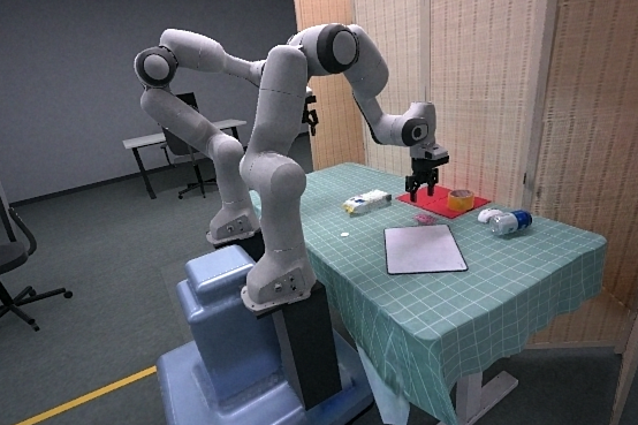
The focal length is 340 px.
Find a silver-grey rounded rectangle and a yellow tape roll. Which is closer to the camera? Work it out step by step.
Silver-grey rounded rectangle: pixel (445, 253), depth ≈ 104.5 cm
Yellow tape roll: pixel (457, 202), depth ≈ 129.1 cm
Depths: 104.5 < 129.1
Closer: silver-grey rounded rectangle
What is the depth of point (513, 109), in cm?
117.3
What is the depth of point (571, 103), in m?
1.090
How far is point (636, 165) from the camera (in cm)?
115.3
